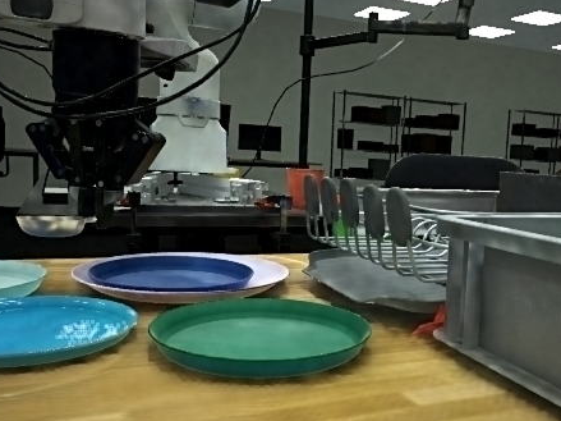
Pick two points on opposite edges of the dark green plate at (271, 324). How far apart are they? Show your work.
Real span ≈ 18.1 cm
Opposite edges: (152, 338), (368, 338)
Span in pixels = 368 − 152 = 216 px
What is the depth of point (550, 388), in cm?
43.8
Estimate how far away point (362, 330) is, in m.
0.550
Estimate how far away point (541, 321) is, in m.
0.453
